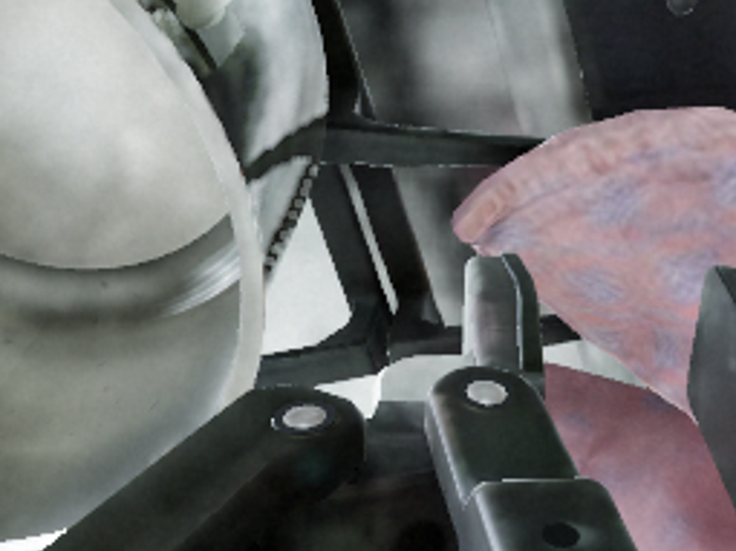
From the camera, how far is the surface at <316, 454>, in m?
0.114
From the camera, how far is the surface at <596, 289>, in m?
0.313
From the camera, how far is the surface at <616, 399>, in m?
0.360
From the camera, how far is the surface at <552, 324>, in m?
0.348
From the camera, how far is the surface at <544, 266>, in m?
0.320
